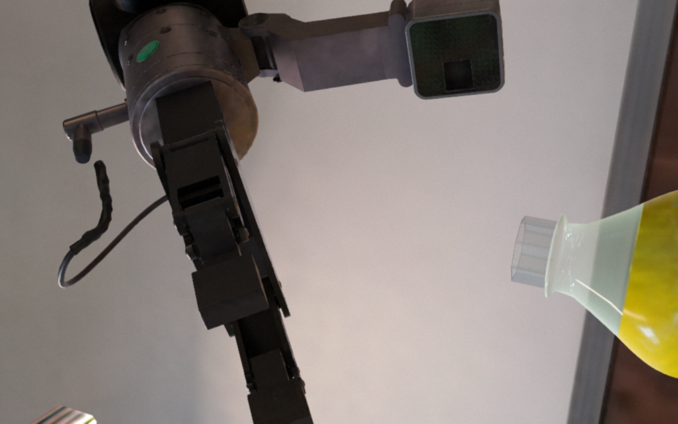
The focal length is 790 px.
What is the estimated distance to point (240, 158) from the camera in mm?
368

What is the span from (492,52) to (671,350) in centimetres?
15.3

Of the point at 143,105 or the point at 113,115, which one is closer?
the point at 143,105

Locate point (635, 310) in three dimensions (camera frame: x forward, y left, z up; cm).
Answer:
(26.5, -9.9, -3.3)

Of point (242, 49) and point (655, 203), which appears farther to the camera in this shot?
point (242, 49)

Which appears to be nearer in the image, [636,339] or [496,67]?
[636,339]

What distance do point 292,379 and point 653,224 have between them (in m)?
0.132

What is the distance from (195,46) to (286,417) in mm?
180

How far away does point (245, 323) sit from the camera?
29.8 centimetres

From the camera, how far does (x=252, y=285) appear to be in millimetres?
219

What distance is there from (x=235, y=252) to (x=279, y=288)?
0.063 metres

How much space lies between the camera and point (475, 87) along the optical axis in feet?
1.190

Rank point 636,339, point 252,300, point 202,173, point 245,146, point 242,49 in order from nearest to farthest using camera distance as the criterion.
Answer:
1. point 252,300
2. point 202,173
3. point 636,339
4. point 245,146
5. point 242,49

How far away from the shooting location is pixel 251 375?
27.6 cm

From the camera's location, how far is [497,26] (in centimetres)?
34.3

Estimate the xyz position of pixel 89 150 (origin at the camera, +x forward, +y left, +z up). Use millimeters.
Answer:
(357, 113, 28)

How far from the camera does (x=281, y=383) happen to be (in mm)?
265

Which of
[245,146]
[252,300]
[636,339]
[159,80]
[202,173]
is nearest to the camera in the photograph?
[252,300]

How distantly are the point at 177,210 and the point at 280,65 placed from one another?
0.177 meters

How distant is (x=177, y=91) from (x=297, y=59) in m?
0.064

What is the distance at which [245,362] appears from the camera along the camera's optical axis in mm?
281

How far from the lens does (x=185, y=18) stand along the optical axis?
381 mm

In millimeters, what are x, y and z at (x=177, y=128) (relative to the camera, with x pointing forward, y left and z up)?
(315, 65, 33)
